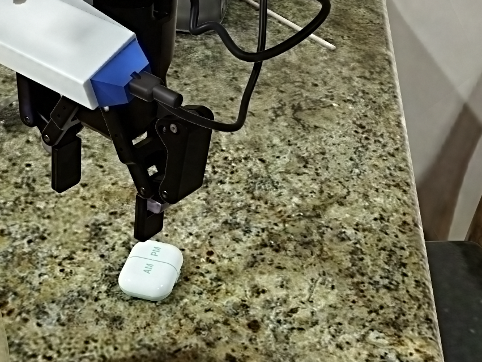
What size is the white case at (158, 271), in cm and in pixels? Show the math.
True size ≈ 4.6 cm
Edges: (124, 264), (178, 276)
Apparent size = √((178 - 124)² + (276 - 264)²) = 55 px
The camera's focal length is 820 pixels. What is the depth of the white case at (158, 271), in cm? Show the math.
Distance from the camera = focal length · true size / apparent size = 820 · 4.6 / 55 = 68.6 cm
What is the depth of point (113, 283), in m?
0.681
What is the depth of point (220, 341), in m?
0.644
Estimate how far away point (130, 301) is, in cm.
66.7
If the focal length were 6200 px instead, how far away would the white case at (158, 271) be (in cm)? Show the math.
Distance from the camera = focal length · true size / apparent size = 6200 · 4.6 / 55 = 518.5 cm
